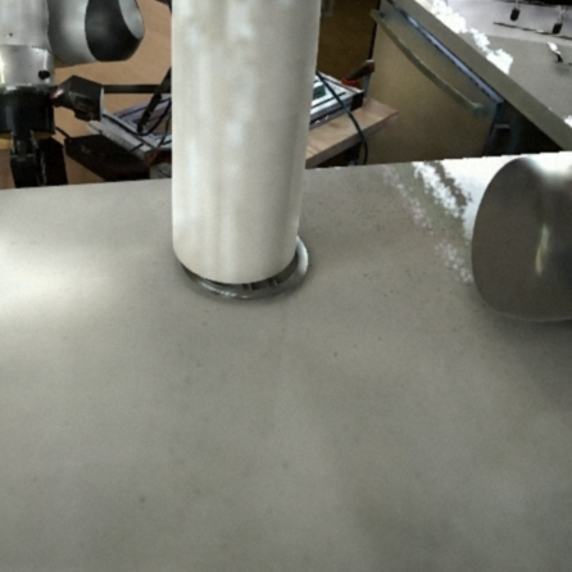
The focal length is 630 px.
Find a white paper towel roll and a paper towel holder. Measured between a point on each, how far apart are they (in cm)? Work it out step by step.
White paper towel roll: at (253, 76), depth: about 46.7 cm
Paper towel holder: at (252, 294), depth: about 60.4 cm
Offset across the image: about 17.4 cm
Depth offset = 60.4 - 46.7 = 13.7 cm
Distance = sqrt(offset across the image^2 + depth offset^2) = sqrt(17.4^2 + 13.7^2) = 22.1 cm
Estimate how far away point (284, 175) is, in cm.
54.3
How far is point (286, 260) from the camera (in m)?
0.628
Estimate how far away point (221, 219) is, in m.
0.558
